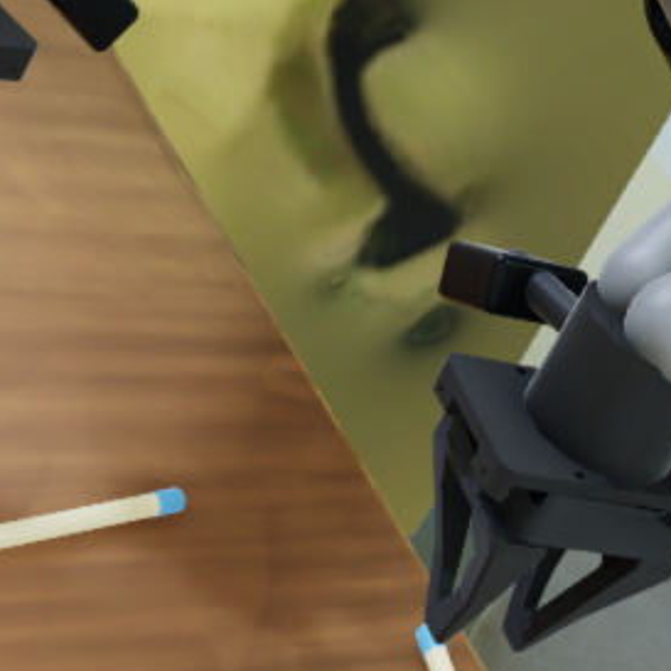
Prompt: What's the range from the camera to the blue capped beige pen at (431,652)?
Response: About 78.6 centimetres

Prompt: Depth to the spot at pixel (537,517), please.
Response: About 66.7 centimetres

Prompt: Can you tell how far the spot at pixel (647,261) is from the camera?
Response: About 66.4 centimetres

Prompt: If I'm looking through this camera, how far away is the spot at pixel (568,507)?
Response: About 66.7 centimetres

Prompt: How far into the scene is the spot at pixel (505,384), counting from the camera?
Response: About 69.6 centimetres

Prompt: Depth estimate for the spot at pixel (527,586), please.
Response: About 74.8 centimetres

